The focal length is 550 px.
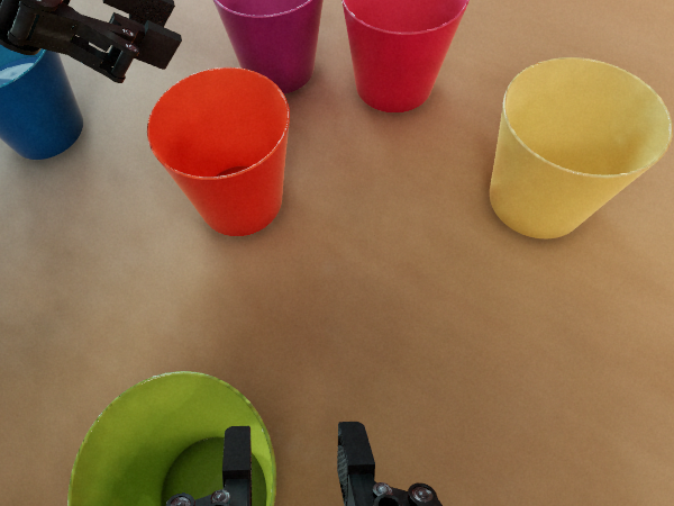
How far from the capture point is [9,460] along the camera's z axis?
0.278 metres

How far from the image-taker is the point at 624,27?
0.411 meters

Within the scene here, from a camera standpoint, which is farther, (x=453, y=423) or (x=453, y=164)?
(x=453, y=164)

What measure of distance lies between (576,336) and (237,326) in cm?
18.0

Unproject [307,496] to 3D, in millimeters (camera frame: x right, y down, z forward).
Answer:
(-16, 112, 275)

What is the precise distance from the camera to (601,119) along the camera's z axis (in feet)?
1.013

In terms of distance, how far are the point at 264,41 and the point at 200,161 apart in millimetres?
86

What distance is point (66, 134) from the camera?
35.1cm

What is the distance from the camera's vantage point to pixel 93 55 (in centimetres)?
21.7

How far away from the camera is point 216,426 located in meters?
0.268

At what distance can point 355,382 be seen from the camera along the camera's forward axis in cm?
29.8

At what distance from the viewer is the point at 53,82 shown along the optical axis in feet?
1.029

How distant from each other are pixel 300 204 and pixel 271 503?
187mm

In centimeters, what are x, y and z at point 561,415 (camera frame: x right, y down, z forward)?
(10.7, 7.6, 29.3)

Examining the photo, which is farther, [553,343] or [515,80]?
[553,343]

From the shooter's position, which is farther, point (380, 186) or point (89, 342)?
point (380, 186)

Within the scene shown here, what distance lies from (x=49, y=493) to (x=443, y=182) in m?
0.276

